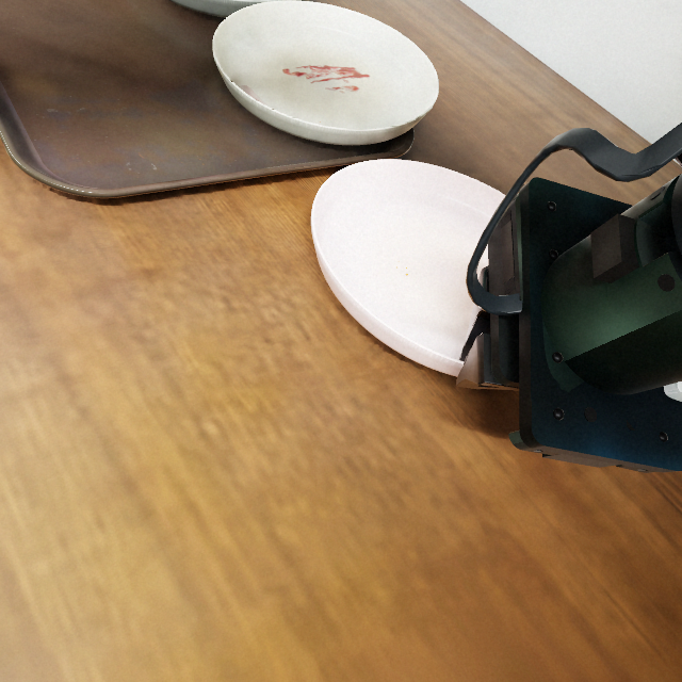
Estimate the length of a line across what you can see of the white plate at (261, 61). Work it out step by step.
Real size ≈ 18.5 cm
Opposite edges: (212, 45), (435, 101)
Size in pixels = sqrt((435 - 212)^2 + (101 - 45)^2) = 230 px
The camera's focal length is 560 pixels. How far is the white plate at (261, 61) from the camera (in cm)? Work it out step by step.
Distance from the camera = focal length * real size / size in pixels = 560 * 18.5 / 230 = 45.0 cm
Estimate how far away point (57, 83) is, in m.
0.378
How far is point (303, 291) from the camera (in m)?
0.331
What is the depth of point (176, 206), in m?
0.344
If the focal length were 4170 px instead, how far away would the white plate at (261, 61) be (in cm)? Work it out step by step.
Distance from the camera = focal length * real size / size in pixels = 4170 * 18.5 / 230 = 335.4 cm
